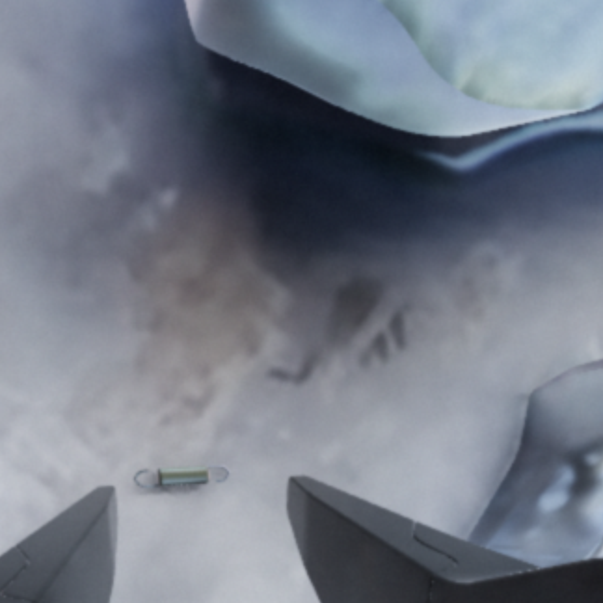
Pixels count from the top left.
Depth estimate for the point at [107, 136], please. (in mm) 129 millimetres
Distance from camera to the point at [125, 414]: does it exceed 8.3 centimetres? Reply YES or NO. YES
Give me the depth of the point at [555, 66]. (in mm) 121 millimetres
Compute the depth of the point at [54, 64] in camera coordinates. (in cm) 12.5 centimetres
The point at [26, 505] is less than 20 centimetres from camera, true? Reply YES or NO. YES
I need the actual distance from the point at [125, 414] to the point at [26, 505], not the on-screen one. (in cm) 3.9 centimetres
